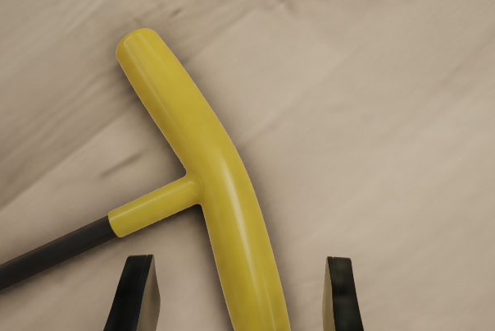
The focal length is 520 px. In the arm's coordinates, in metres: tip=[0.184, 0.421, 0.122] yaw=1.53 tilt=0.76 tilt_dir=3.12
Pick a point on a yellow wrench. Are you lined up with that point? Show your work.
Yellow wrench: pixel (193, 126)
Where the gripper would land if lowered straight down: (246, 271)
Gap right in the image ≈ -0.020 m
Gap up in the image ≈ 0.051 m
Image right, in the arm's axes = (cos(yaw), sin(yaw)) = (cos(1.53), sin(1.53)) = (0.041, 0.999)
Image up, in the arm's axes = (-sin(yaw), cos(yaw)) = (-0.999, 0.041)
Move = gap right · image right + gap up · image up = -0.020 · (0.041, 0.999) + 0.051 · (-0.999, 0.041) = (-0.052, -0.018) m
New position = tip + move = (0.184, 0.421) + (-0.052, -0.018) = (0.132, 0.403) m
Length of the move = √((-0.052)² + (-0.018)²) = 0.055 m
Lined up (within 0.02 m)? 0.055 ≥ 0.02, so no
